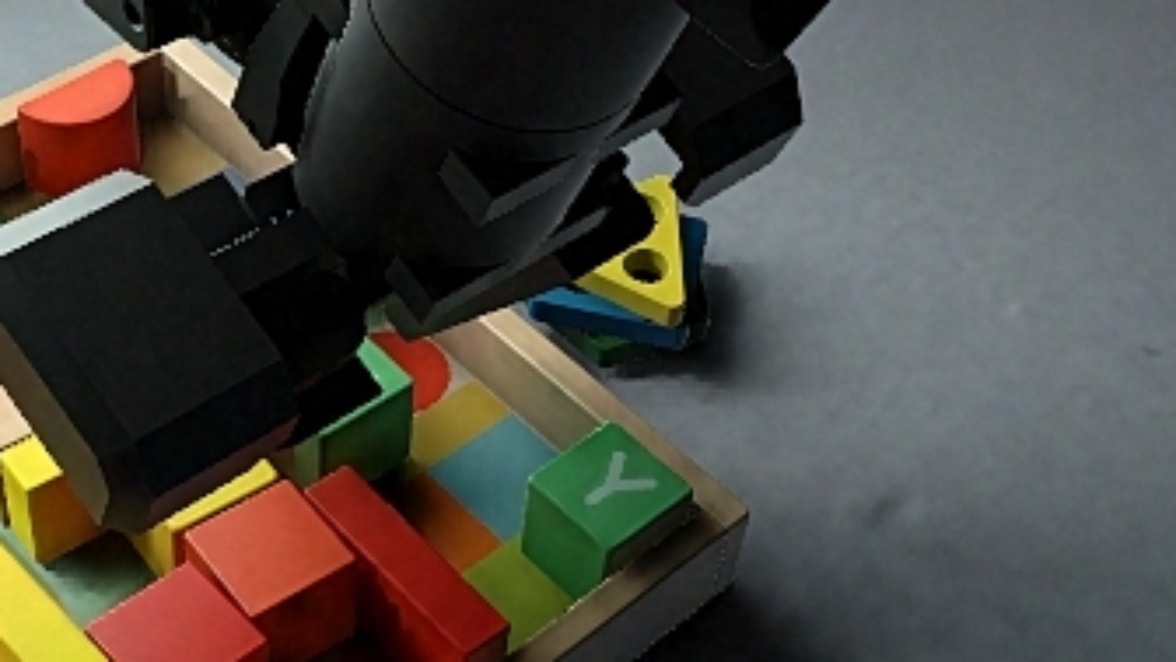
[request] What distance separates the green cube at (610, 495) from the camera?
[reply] around 49.5 cm
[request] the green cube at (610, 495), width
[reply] around 4.2 cm
